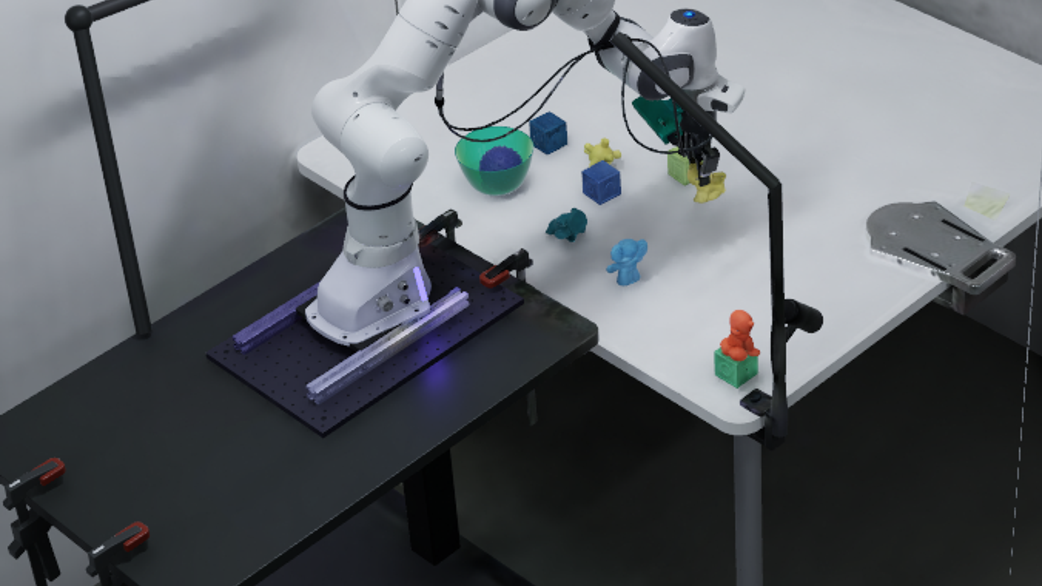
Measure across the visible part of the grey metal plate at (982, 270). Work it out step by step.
Real size ≈ 27.0 cm
Opposite edges: (873, 211), (994, 291)
Apparent size = √((994 - 873)² + (291 - 211)²) = 145 px
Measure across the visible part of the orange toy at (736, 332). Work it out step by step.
Real size ≈ 8.5 cm
Opposite edges: (732, 312), (742, 360)
Apparent size = √((742 - 732)² + (360 - 312)²) = 49 px
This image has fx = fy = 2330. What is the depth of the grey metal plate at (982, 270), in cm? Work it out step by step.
Distance = focal length × real size / apparent size = 2330 × 27.0 / 145 = 433.9 cm
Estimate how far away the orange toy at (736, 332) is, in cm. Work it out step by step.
Distance = focal length × real size / apparent size = 2330 × 8.5 / 49 = 404.2 cm
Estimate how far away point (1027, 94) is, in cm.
465.0
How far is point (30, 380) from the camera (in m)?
4.374
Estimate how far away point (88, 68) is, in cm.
394.0
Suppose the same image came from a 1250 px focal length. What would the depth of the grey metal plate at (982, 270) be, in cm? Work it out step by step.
Distance = focal length × real size / apparent size = 1250 × 27.0 / 145 = 232.8 cm
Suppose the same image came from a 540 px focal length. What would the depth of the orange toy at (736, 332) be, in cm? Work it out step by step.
Distance = focal length × real size / apparent size = 540 × 8.5 / 49 = 93.7 cm
